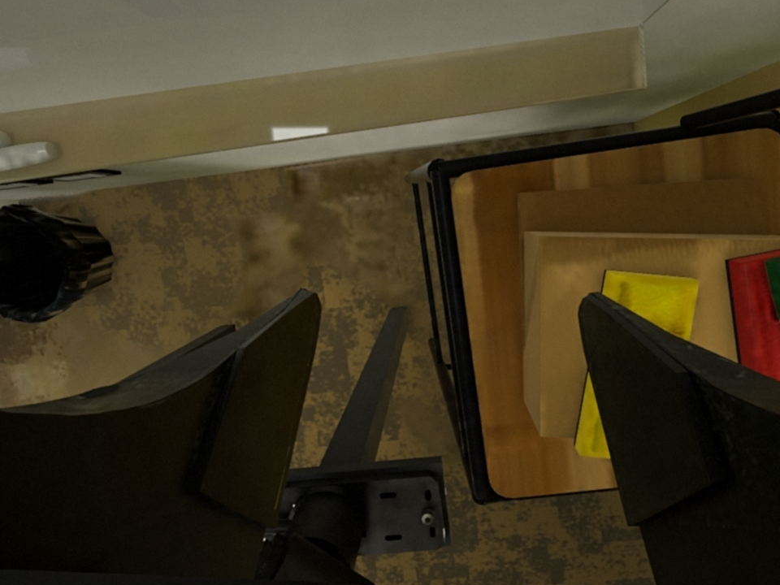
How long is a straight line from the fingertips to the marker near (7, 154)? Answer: approximately 44.6 centimeters
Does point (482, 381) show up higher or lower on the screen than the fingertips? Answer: lower
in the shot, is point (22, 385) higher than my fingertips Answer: no
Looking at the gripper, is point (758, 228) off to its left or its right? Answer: right
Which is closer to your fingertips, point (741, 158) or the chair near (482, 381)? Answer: the chair near (482, 381)
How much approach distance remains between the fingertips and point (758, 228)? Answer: approximately 19.2 centimeters
